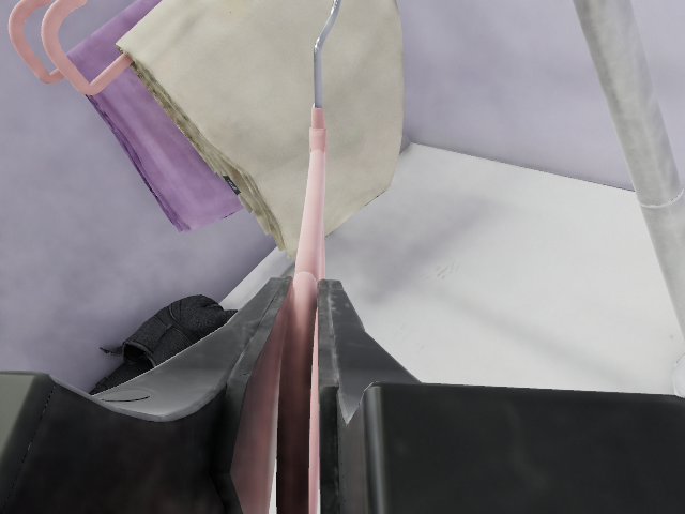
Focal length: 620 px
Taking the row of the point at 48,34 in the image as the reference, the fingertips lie below it.
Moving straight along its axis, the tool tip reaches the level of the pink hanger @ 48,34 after 34 cm.
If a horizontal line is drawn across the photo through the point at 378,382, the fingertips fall above it.
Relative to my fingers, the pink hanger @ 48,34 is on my left.
